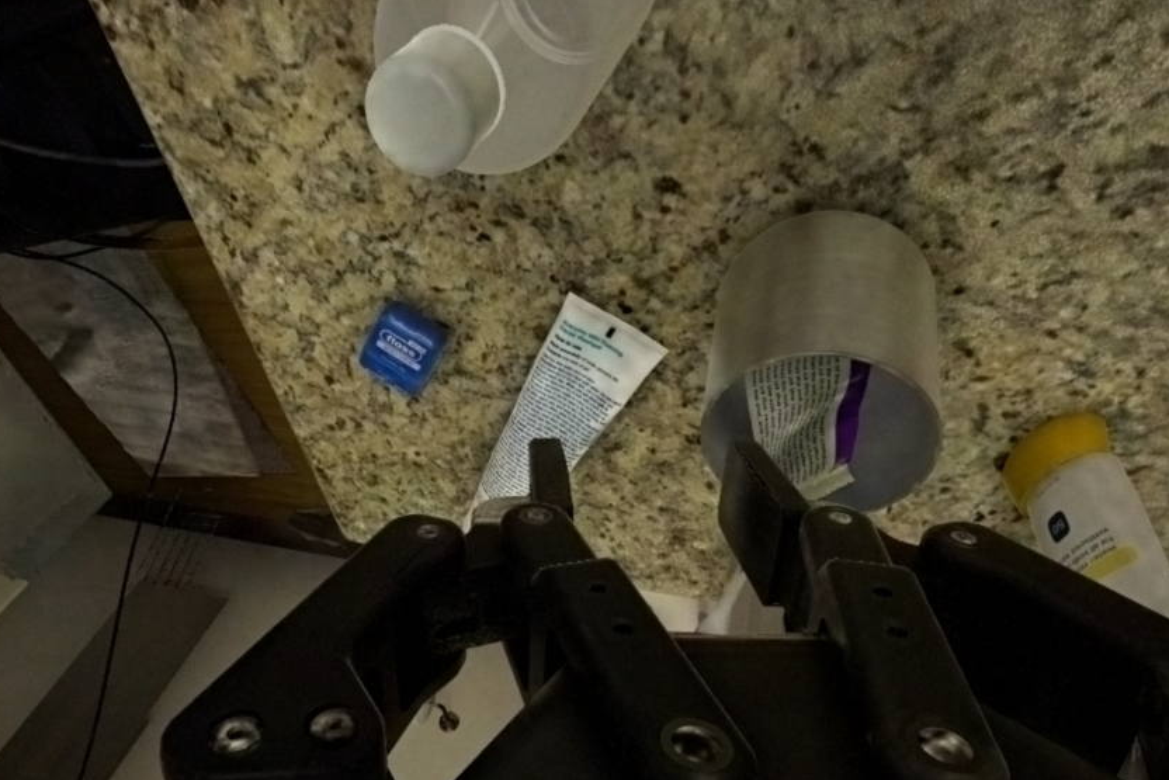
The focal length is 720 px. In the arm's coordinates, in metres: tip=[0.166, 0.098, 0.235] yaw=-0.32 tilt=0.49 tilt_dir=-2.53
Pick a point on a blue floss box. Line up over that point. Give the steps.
Blue floss box: pixel (394, 360)
Where the gripper would land: (729, 152)
Error right in the picture: about -0.160 m
Error up in the picture: about -0.137 m
Picture right, in the arm's axes = (cos(yaw), sin(yaw)) = (cos(-0.32), sin(-0.32)) = (0.949, -0.315)
Picture up, in the arm's axes = (-sin(yaw), cos(yaw)) = (0.315, 0.949)
Move = error right * picture right + error up * picture up = -0.160 * (0.949, -0.315) + (-0.137) * (0.315, 0.949) = (-0.195, -0.080) m
New position = tip + move = (0.166, 0.098) + (-0.195, -0.080) = (-0.029, 0.018) m
Distance to move = sqrt((-0.195)^2 + (-0.080)^2) = 0.211 m
Lined up before the move (within 0.02 m)? 0.211 >= 0.02, so no
